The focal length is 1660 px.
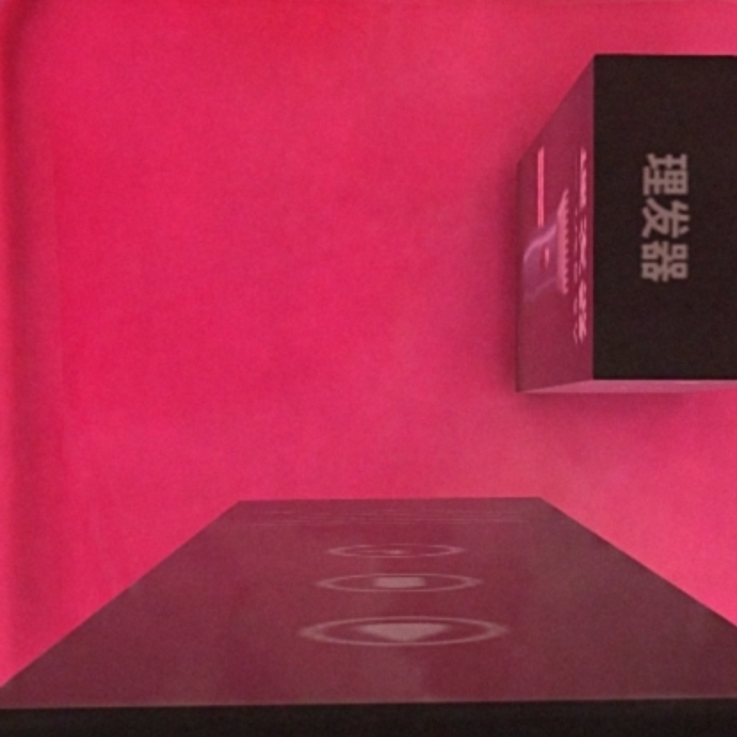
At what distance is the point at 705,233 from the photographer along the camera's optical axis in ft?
1.39

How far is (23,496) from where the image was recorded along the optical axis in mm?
593

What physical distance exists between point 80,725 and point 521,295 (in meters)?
0.52

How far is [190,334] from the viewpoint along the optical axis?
0.60 m

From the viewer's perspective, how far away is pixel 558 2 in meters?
0.60

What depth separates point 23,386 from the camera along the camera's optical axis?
0.59 meters

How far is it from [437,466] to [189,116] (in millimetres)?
151

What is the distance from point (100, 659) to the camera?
0.270 feet

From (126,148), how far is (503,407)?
16.1 cm

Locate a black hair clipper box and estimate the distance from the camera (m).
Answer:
(638, 242), 0.422 m

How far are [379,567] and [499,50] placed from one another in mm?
494

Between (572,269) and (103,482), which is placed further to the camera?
(103,482)

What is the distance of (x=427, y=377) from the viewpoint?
1.965 ft

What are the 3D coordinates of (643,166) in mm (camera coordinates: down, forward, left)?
(-51, 423, -69)

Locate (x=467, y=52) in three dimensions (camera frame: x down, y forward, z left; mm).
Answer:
(-111, 600, -35)

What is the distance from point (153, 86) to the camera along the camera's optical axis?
0.60 metres
